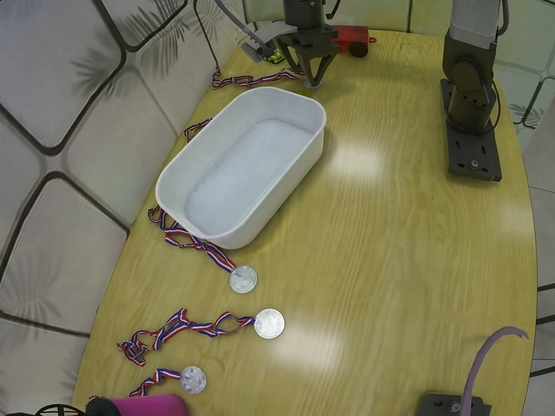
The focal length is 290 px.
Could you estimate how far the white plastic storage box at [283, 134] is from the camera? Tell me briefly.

The white plastic storage box at [283, 134] has a depth from the camera of 446 millimetres.

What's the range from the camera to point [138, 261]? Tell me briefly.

Looking through the camera, point [138, 261] is about 394 millimetres away.

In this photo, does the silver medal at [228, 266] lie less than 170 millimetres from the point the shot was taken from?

No

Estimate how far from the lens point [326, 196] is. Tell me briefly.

The depth of point [326, 196] is 375 millimetres.

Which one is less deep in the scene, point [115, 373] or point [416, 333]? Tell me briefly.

Between point [115, 373] and point [416, 333], the lens is nearest to point [416, 333].

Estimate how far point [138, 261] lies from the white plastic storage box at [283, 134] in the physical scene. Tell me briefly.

The distance of the white plastic storage box at [283, 134] from point [138, 261] is about 302 millimetres.

